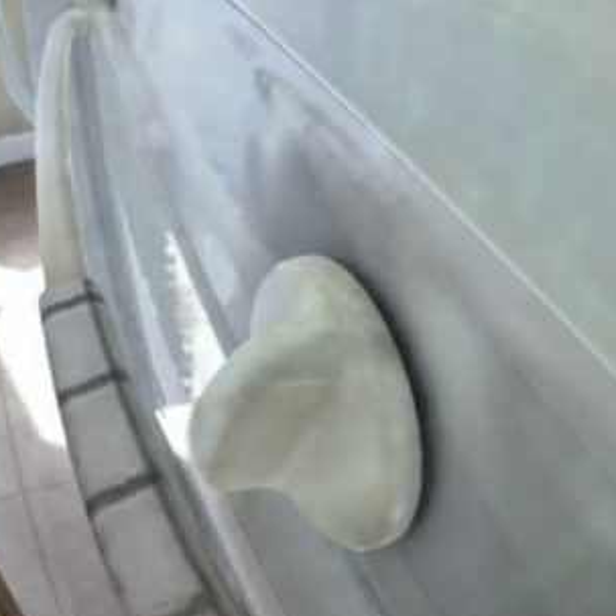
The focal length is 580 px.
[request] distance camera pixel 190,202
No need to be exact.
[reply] About 18 centimeters.
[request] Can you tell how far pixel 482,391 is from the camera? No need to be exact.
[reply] About 7 centimeters.
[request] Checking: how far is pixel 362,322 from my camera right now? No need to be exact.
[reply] About 8 centimeters.
